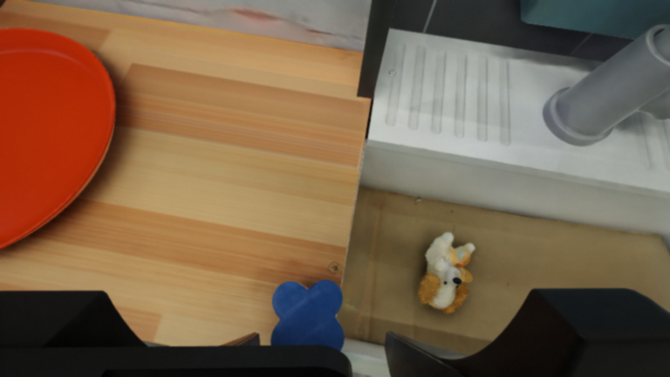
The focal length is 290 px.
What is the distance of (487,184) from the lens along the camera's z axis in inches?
10.63

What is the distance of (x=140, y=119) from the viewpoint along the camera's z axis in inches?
8.96

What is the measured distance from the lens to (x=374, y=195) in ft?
1.06

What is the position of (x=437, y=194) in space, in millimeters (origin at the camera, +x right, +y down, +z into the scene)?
(109, 6, 313)

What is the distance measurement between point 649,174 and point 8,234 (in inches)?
17.90

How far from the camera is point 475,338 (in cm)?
26.0

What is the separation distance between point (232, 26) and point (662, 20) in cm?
30.9

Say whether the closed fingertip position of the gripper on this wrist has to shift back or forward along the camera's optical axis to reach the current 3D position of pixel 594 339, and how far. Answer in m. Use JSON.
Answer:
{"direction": "back", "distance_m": 0.107}

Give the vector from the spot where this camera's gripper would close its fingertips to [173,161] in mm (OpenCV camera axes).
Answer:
(-113, -96, 68)

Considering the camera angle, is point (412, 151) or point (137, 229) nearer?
point (137, 229)

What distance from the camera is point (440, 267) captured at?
0.25 meters

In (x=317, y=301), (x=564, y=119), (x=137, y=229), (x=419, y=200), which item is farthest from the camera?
(x=419, y=200)

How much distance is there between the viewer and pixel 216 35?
10.17 inches

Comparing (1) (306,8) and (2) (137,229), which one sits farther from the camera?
(1) (306,8)

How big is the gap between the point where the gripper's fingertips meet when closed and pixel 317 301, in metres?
0.02

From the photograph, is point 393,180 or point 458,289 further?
point 393,180

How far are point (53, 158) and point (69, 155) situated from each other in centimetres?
1.0

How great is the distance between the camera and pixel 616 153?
230 millimetres

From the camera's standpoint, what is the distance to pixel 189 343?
0.579 feet

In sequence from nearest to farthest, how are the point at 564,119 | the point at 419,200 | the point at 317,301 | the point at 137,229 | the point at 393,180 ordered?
the point at 317,301 → the point at 137,229 → the point at 564,119 → the point at 393,180 → the point at 419,200

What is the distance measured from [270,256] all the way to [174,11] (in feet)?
0.74

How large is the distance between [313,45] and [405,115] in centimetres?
10.2

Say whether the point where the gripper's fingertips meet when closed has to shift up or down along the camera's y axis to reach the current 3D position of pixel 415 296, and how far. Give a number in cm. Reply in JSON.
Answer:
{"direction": "down", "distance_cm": 2.5}

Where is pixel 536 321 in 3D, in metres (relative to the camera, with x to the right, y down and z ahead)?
(0.034, 0.023, 0.050)

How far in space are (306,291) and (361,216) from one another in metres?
0.17

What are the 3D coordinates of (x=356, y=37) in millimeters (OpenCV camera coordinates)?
(18, -125, 243)

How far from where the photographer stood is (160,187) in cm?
20.9
